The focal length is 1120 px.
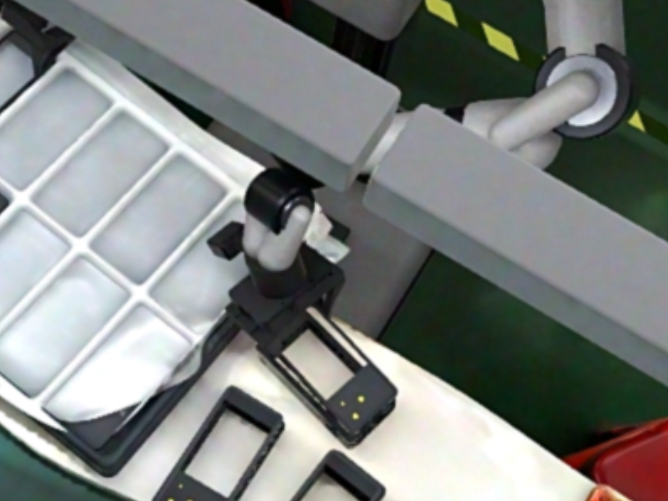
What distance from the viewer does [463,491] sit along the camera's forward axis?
132.1 centimetres

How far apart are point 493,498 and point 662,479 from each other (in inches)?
17.91

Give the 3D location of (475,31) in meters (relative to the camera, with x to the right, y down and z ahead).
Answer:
(0.307, -0.477, 2.429)

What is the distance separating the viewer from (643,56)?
2.452m

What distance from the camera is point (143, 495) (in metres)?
1.280

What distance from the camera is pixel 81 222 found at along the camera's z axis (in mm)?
1361

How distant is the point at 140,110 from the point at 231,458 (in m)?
0.451

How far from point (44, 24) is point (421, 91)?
1161 mm

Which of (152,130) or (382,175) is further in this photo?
(152,130)

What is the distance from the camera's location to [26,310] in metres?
1.309

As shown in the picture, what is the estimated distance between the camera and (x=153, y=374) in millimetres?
1300

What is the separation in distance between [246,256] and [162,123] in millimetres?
315

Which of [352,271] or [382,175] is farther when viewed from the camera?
[352,271]

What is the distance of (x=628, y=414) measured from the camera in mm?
2139

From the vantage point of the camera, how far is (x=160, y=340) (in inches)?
51.81

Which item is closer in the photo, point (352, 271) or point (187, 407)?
point (187, 407)

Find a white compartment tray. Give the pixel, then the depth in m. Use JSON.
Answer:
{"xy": [142, 422], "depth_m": 1.266}

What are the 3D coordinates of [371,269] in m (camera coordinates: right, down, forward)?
(0.066, 0.034, 1.988)
